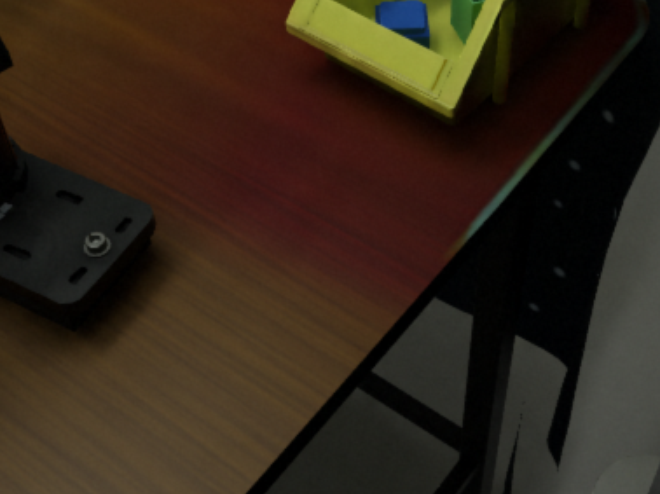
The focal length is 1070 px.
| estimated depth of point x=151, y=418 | 493 mm |
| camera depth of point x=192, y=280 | 543 mm |
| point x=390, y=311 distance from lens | 525 mm |
